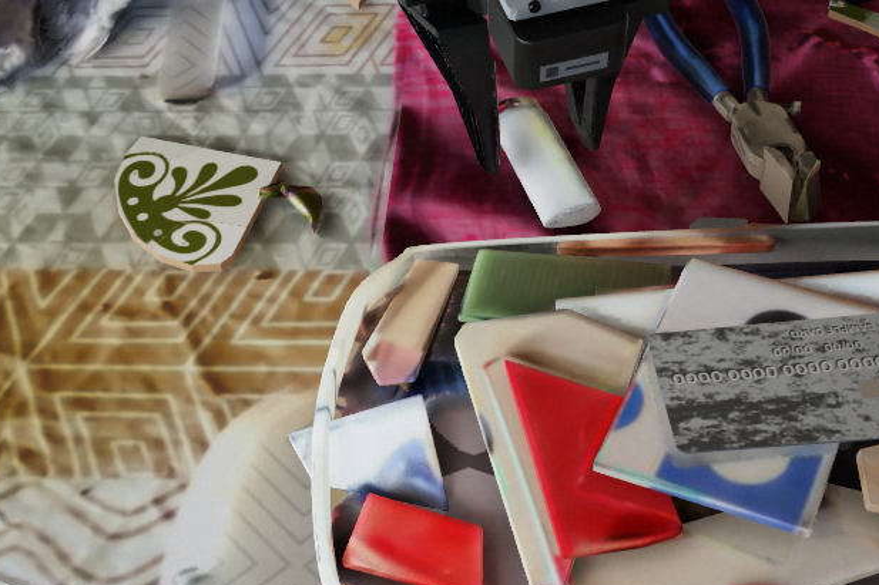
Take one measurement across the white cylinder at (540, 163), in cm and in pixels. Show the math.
Actual size ≈ 2.5 cm
Edge pixels: (517, 176), (566, 149)
Size in the image = √((566 − 517)² + (176 − 149)²) = 56 px
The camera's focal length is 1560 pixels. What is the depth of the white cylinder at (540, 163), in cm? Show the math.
Distance from the camera = focal length × actual size ÷ size in the image = 1560 × 2.5 ÷ 56 = 69.6 cm
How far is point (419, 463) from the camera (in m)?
0.523
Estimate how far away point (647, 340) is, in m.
0.534
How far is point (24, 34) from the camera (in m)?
0.749
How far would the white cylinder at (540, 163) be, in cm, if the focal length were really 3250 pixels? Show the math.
Distance from the camera = focal length × actual size ÷ size in the image = 3250 × 2.5 ÷ 56 = 145.1 cm
